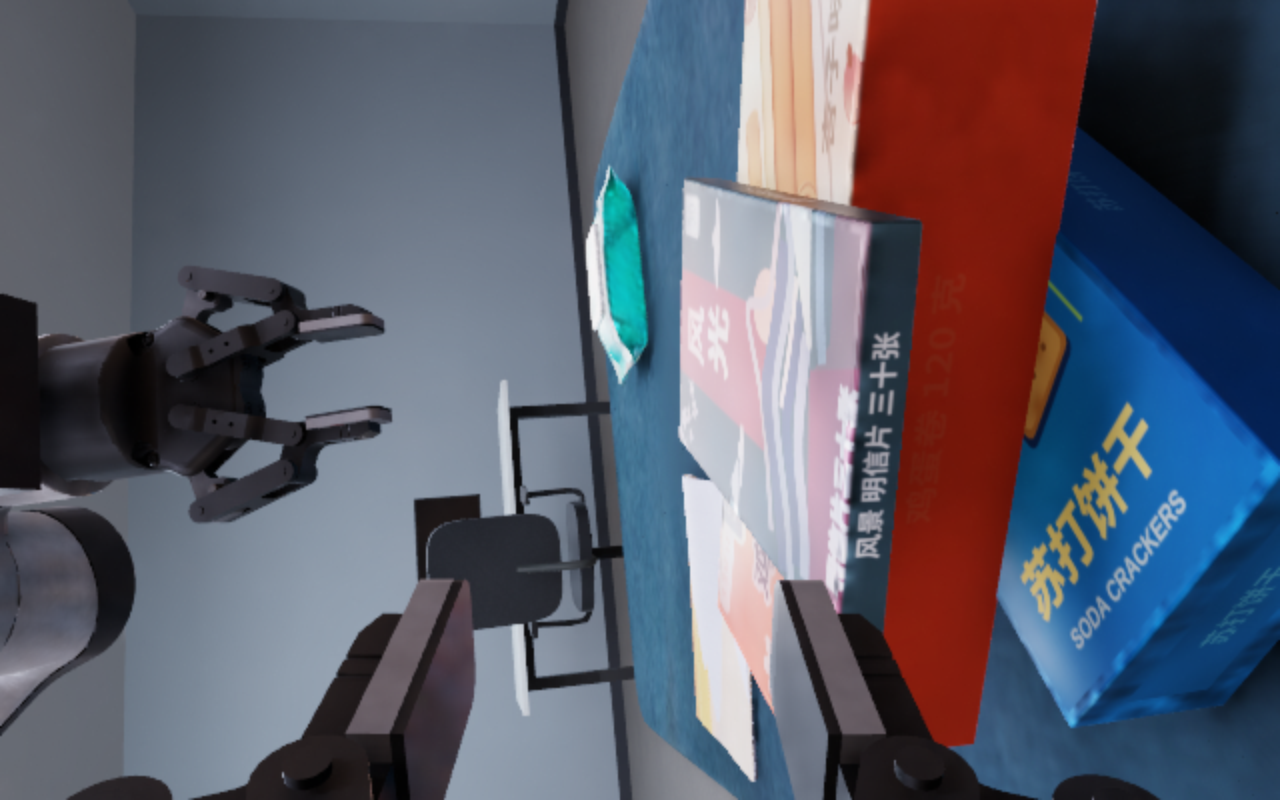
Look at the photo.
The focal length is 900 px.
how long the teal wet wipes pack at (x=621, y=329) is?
Around 8.3 inches, longest side.
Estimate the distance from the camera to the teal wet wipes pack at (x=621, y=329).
Roughly 36.2 inches.
